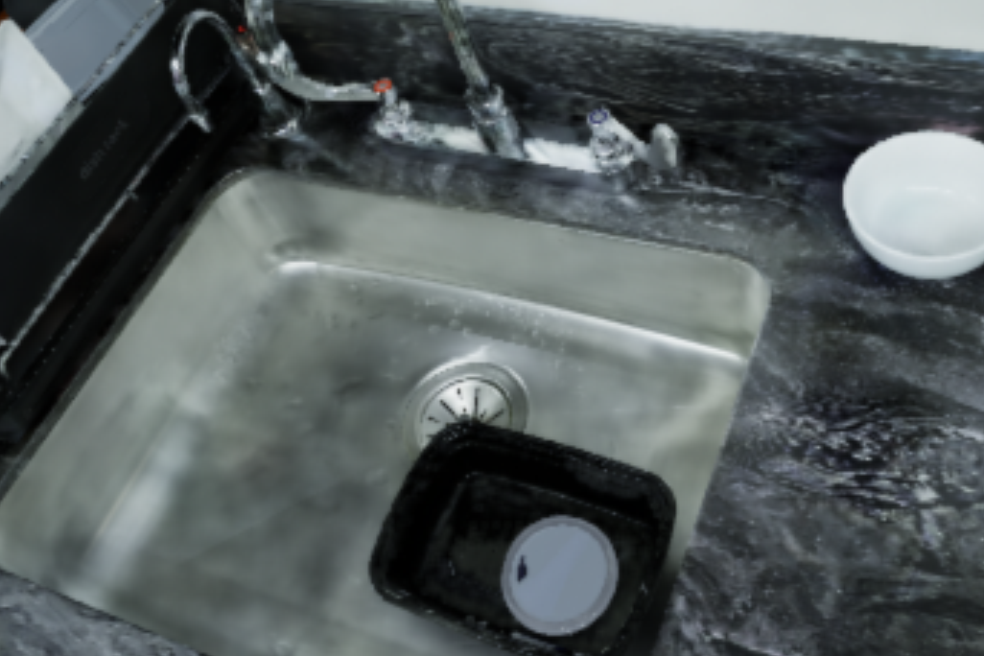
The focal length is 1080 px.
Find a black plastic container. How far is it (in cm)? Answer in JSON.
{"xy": [447, 533], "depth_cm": 88.4}
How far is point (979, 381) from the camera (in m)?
0.71
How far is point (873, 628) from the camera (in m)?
0.63
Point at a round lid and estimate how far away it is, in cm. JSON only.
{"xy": [542, 565], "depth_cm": 83.8}
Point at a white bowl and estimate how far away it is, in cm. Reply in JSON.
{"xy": [893, 194], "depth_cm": 80.9}
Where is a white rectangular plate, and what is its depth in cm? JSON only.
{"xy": [10, 79], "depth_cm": 81.8}
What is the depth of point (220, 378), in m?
1.03
